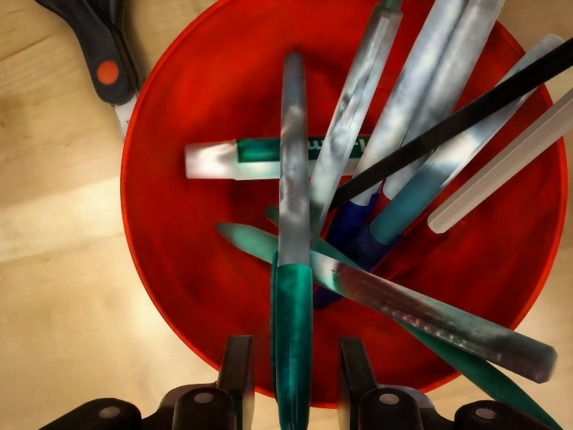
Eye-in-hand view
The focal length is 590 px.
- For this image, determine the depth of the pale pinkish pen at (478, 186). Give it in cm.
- Approximately 18.8 cm
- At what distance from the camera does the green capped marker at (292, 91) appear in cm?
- Approximately 22.1 cm
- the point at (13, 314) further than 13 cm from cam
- Yes
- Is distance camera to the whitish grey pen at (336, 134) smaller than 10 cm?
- No
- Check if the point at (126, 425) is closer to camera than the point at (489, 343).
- Yes
